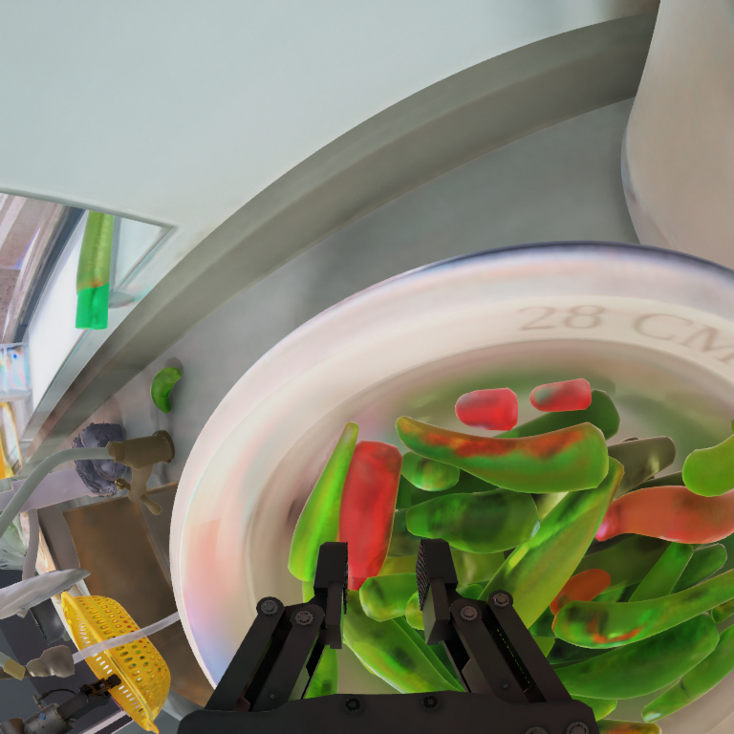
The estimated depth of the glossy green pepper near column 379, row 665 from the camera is 11 cm.
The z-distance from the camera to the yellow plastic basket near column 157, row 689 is 29 cm.
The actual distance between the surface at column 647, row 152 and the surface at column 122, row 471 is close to 46 cm.
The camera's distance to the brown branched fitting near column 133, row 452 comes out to 24 cm.
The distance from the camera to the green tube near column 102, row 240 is 17 cm.
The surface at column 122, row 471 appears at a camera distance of 31 cm.
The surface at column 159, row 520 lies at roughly 65 cm from the camera.
